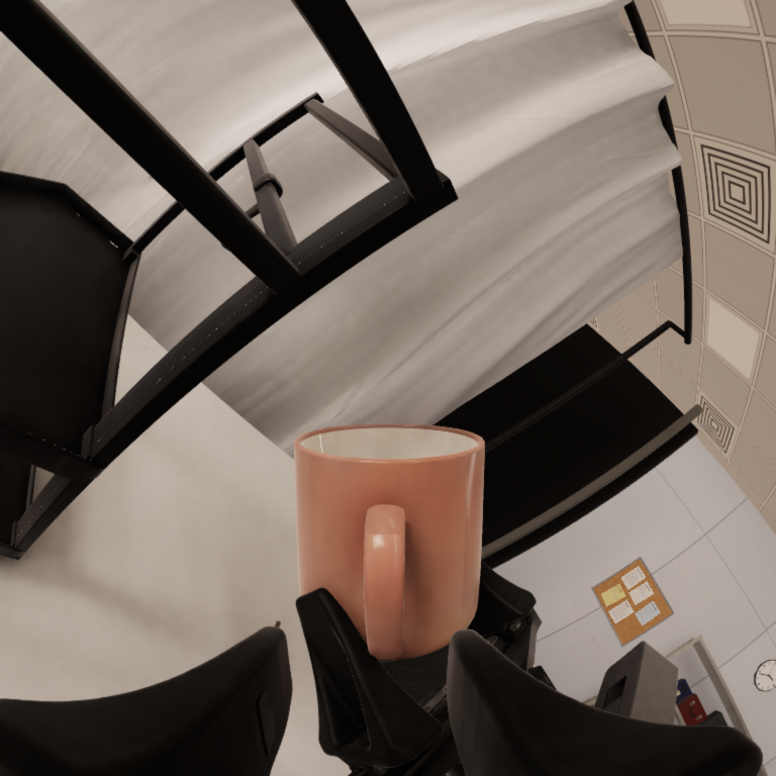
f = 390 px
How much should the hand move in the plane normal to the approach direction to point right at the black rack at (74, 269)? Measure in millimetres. Left: 228 millimetres, up: 164 millimetres
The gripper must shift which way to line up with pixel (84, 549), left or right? Left
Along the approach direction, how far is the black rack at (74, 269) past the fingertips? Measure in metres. About 0.126 metres
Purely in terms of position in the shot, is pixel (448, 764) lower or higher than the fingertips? Lower
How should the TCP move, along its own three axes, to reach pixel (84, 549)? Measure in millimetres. Left: 271 millimetres, down: 65 millimetres, forward: 191 millimetres
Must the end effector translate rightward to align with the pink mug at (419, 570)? Yes
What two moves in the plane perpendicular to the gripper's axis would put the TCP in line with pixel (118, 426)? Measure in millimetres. Left: 122 millimetres, up: 54 millimetres
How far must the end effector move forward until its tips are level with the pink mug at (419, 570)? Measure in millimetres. About 52 millimetres
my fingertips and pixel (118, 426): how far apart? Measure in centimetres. About 15.1 centimetres
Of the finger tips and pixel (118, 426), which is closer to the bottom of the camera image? The finger tips
